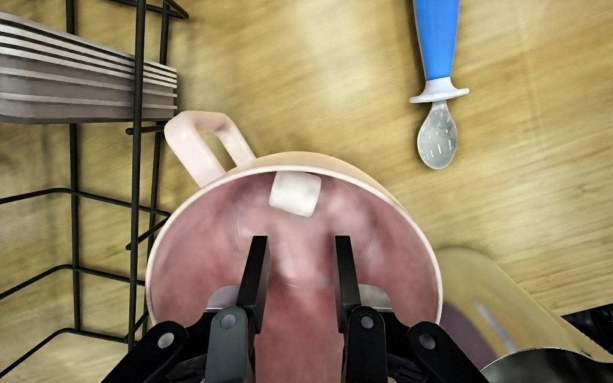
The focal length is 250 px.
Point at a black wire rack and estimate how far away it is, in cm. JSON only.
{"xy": [136, 112], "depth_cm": 12.3}
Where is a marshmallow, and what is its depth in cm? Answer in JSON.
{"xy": [296, 200], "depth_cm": 15.2}
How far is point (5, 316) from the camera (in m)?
0.230
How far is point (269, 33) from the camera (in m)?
0.159
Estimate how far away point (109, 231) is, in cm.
20.2
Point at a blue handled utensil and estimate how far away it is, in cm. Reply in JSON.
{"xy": [433, 44], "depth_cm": 14.2}
